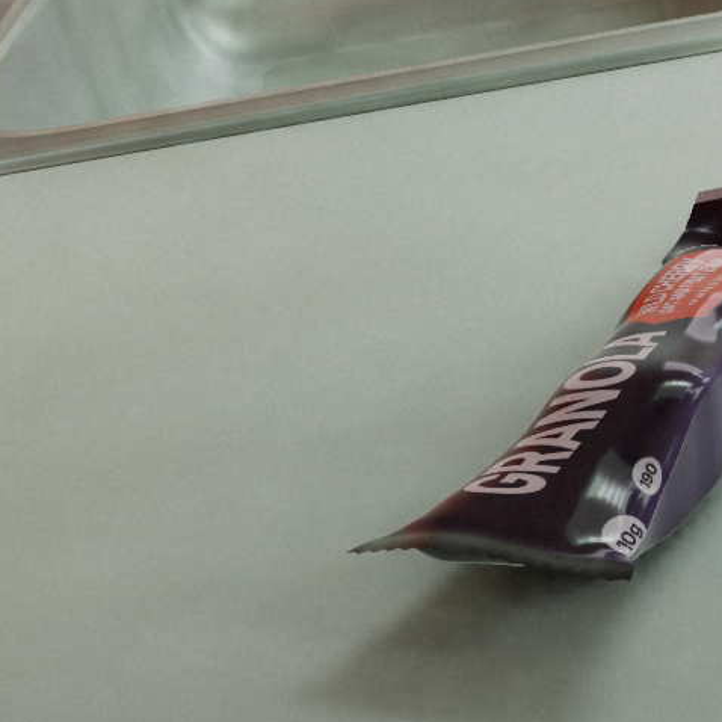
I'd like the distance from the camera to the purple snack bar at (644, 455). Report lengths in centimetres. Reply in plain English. The depth at the purple snack bar at (644, 455) is 31.6 cm.
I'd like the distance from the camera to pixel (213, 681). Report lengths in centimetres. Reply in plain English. The depth at pixel (213, 681) is 32.0 cm.
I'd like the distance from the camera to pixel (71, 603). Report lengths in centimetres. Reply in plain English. The depth at pixel (71, 603) is 35.1 cm.
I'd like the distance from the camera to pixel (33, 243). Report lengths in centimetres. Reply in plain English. The depth at pixel (33, 243) is 51.3 cm.
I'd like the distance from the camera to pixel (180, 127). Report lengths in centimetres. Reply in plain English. The depth at pixel (180, 127) is 56.3 cm.
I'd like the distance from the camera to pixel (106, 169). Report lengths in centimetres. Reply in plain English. The depth at pixel (106, 169) is 55.2 cm.
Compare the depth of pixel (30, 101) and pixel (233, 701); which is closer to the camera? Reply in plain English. Comparing pixel (30, 101) and pixel (233, 701), the smaller distance from the camera belongs to pixel (233, 701).
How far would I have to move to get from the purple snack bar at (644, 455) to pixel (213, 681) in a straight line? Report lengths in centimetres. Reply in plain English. A string stretched from the purple snack bar at (644, 455) to pixel (213, 681) would measure 8.5 cm.
